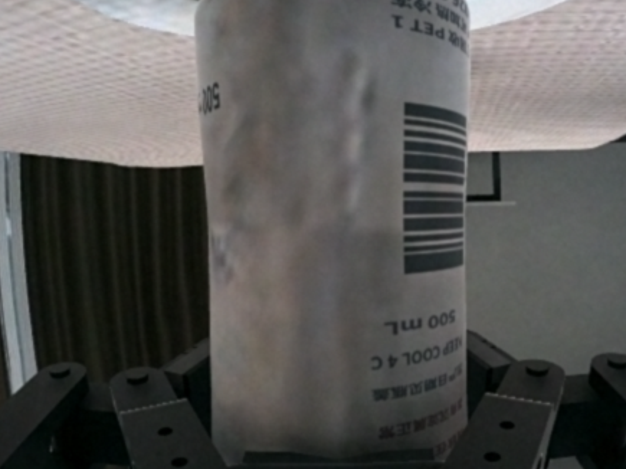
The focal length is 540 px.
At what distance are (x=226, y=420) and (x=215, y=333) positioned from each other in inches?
0.68

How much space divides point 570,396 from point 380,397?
43 mm

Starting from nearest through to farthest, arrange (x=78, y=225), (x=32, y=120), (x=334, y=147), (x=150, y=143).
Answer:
(x=334, y=147) → (x=32, y=120) → (x=150, y=143) → (x=78, y=225)

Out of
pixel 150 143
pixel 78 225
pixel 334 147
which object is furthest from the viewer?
pixel 78 225

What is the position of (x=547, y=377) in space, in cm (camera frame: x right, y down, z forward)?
(4.7, 2.9, 9.9)

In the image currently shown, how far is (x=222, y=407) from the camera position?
4.01 inches

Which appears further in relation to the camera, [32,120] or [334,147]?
[32,120]

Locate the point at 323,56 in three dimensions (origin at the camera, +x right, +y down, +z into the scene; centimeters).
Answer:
(0.1, -2.9, 8.6)

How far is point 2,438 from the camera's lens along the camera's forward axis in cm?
8.2

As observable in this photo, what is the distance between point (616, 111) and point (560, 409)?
0.334 m

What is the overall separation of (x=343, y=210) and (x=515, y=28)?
14.5 cm

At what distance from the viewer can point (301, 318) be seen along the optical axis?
0.090 metres

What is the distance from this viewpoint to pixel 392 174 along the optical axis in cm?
8.9

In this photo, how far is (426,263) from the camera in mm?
93

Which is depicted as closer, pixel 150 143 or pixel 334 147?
pixel 334 147

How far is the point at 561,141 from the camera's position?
0.546m

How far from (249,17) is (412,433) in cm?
7.9

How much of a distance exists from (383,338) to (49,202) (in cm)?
86.8

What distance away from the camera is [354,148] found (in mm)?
88

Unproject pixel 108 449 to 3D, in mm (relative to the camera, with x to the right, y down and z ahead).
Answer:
(-44, 46, 105)

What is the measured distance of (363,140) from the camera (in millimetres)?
88

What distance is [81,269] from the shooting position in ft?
2.812
